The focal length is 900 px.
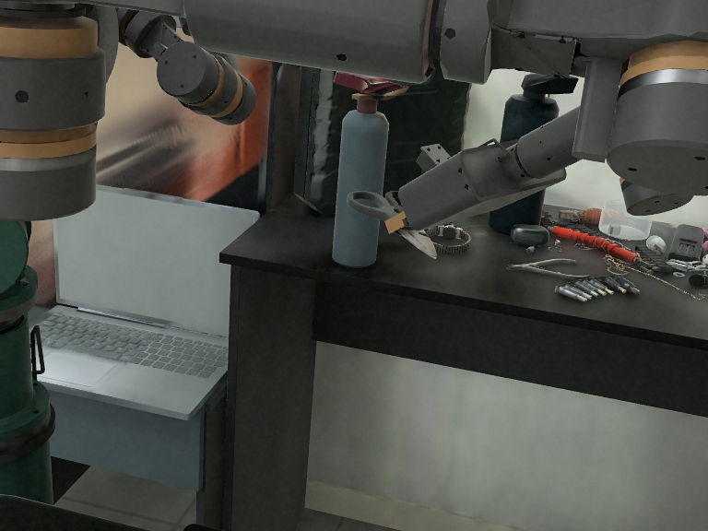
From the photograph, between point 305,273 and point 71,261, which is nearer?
point 305,273

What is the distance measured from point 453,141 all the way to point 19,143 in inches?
43.00

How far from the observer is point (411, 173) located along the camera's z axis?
1478mm

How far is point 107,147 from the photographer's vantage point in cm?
145.0

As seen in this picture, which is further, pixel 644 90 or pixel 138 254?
pixel 138 254

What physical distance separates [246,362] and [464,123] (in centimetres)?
54.0

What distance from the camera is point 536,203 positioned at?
4.565ft

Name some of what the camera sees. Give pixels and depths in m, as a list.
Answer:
- dark-handled scissors (384, 209): 0.967 m

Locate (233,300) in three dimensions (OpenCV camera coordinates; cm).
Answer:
(-17.4, 5.1, 129.5)

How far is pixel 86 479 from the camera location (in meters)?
1.992

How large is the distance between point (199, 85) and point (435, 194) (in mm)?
357

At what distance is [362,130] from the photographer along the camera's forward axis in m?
1.159

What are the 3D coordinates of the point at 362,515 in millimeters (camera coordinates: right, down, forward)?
(19, 539, 1931)

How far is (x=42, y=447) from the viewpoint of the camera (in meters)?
1.006

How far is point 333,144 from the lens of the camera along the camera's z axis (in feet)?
4.493

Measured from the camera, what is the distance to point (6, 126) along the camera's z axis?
468 mm

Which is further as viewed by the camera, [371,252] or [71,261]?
[71,261]

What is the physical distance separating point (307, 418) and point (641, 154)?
4.915ft
